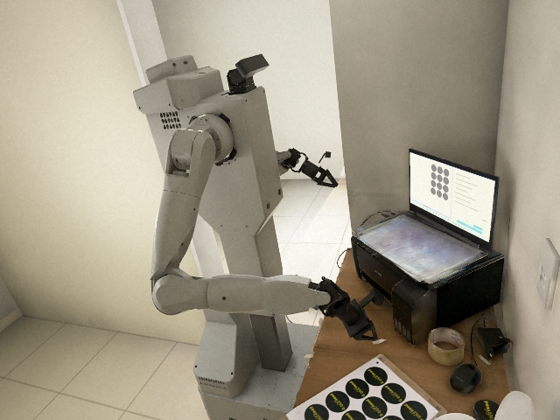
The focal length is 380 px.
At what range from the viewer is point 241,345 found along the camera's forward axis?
1683mm

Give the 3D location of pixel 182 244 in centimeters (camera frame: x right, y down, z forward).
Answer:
(-28.7, 10.2, 110.8)

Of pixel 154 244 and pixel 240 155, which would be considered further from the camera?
pixel 240 155

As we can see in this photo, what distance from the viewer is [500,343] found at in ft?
3.28

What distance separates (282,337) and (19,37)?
1790 millimetres

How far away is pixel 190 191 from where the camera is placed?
1.08 metres

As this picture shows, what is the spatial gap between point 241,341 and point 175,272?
765 millimetres

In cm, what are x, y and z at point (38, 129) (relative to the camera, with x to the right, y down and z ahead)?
(-122.9, -40.8, 191.8)

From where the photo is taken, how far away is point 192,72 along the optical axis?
1263 mm

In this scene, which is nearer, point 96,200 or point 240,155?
point 240,155

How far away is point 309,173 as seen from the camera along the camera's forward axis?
1.54m

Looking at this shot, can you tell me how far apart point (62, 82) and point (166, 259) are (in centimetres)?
119.7

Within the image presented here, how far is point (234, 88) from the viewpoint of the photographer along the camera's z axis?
3.935 ft

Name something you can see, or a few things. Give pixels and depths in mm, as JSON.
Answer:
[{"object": "black power adapter", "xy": [494, 344], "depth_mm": 1001}, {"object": "laptop", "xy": [471, 213], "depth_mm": 1106}, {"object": "black computer mouse", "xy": [465, 375], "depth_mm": 932}, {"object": "translucent plastic sheets", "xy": [445, 251], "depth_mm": 1121}, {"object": "wide tape roll", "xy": [434, 338], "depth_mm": 1066}]

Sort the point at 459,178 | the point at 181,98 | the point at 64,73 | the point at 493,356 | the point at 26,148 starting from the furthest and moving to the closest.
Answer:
the point at 26,148, the point at 64,73, the point at 181,98, the point at 459,178, the point at 493,356

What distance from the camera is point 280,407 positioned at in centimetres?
155.4

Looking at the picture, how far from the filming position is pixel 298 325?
1.97 metres

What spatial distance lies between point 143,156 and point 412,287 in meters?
1.32
